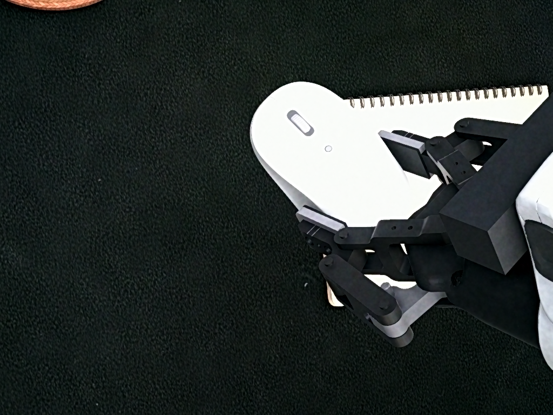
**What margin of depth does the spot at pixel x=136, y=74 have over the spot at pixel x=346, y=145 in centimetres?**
15.5 centimeters

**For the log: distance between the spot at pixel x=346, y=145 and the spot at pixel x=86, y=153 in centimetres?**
22.0 centimeters

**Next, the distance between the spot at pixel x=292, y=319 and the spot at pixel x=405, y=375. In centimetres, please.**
10.2 centimeters

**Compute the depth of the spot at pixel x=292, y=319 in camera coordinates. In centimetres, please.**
69.4 centimeters

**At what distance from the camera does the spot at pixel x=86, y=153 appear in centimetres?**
65.4 centimeters

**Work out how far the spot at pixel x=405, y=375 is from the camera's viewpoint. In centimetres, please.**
72.0 centimeters

